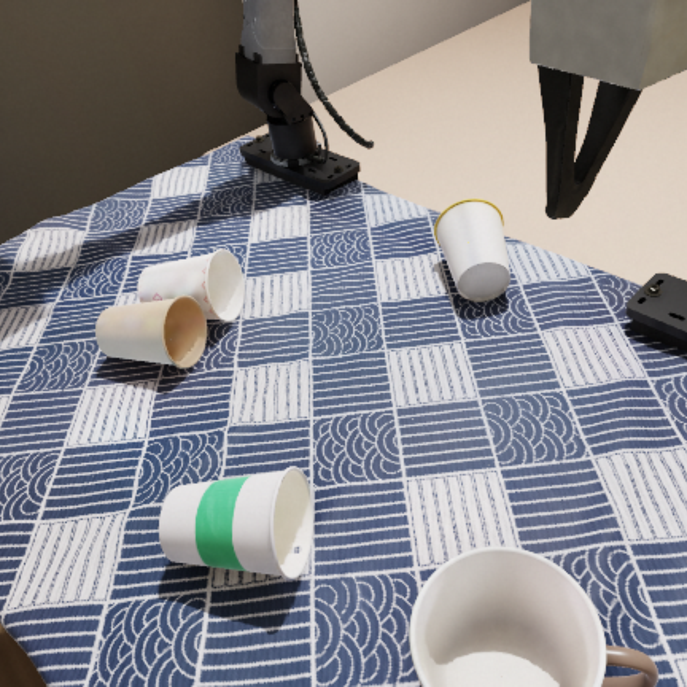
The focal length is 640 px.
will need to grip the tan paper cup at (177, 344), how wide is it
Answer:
Around 58 mm.
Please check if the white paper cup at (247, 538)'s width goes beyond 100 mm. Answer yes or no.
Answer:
No.
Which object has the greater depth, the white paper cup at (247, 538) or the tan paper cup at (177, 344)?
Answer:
The tan paper cup.
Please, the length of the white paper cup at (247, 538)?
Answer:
Around 111 mm.
